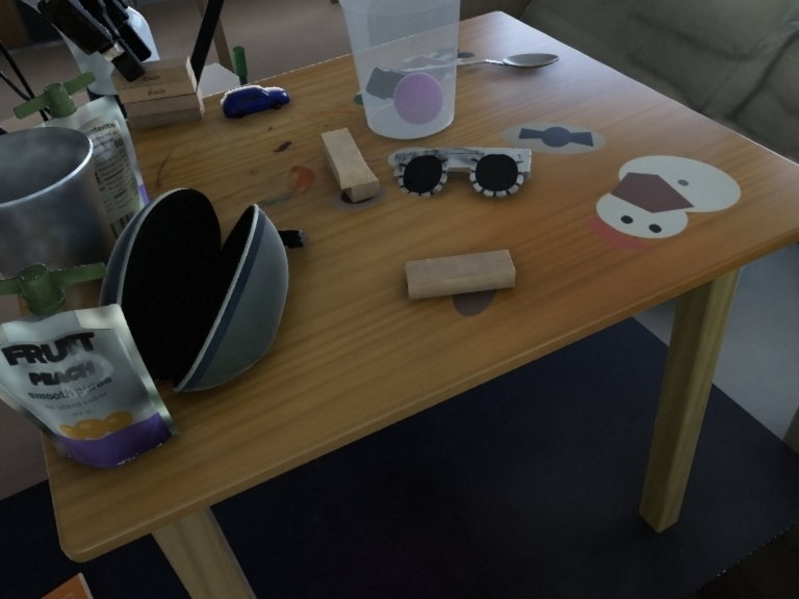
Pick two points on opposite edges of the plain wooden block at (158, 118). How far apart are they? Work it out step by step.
Actual span: about 7.7 cm
Opposite edges: (130, 124), (204, 109)
Span in the image = sqrt((204 - 130)^2 + (124 - 109)^2) = 76 px
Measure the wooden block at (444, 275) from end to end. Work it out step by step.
Actual span: about 7.5 cm
Opposite edges: (405, 281), (513, 267)
Span in the image = sqrt((513 - 405)^2 + (281 - 267)^2) = 109 px
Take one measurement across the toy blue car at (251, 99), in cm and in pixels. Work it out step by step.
Actual span: about 7.0 cm
Opposite edges: (220, 107), (285, 92)
Span in the image = sqrt((285 - 220)^2 + (107 - 92)^2) = 67 px
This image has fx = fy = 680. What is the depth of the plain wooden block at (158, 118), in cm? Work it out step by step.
Depth = focal length * actual span / span in the image = 680 * 7.7 / 76 = 68.9 cm
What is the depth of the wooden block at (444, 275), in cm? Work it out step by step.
Depth = focal length * actual span / span in the image = 680 * 7.5 / 109 = 46.8 cm
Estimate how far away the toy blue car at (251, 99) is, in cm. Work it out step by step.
Depth = focal length * actual span / span in the image = 680 * 7.0 / 67 = 71.0 cm
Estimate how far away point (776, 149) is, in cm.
146.6
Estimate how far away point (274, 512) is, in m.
0.965
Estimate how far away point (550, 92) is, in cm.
69.0
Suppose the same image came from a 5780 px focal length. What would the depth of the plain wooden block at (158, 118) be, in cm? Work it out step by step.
Depth = focal length * actual span / span in the image = 5780 * 7.7 / 76 = 585.6 cm
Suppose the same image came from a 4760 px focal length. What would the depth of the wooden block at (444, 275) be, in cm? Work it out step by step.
Depth = focal length * actual span / span in the image = 4760 * 7.5 / 109 = 327.5 cm
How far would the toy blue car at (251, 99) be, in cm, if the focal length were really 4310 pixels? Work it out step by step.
Depth = focal length * actual span / span in the image = 4310 * 7.0 / 67 = 450.3 cm
